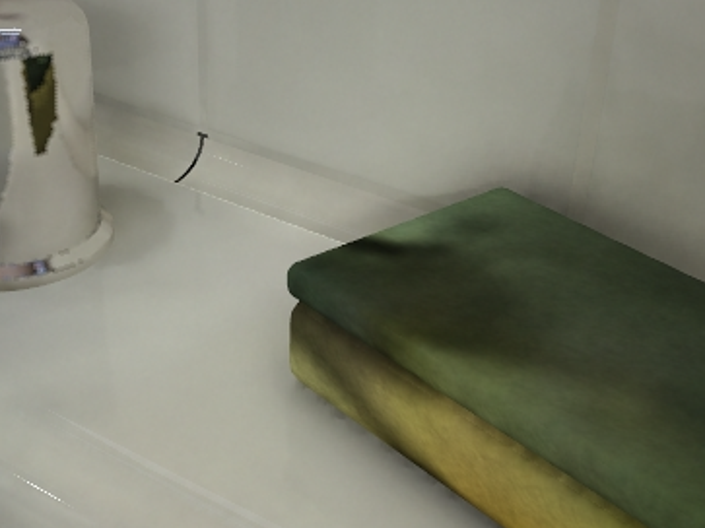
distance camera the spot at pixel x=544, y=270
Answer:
22.8 cm
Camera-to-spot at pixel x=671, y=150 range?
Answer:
24.6 cm
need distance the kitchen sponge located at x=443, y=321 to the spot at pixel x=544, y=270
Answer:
3.0 cm
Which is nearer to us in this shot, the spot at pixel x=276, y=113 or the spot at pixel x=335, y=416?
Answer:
the spot at pixel x=335, y=416
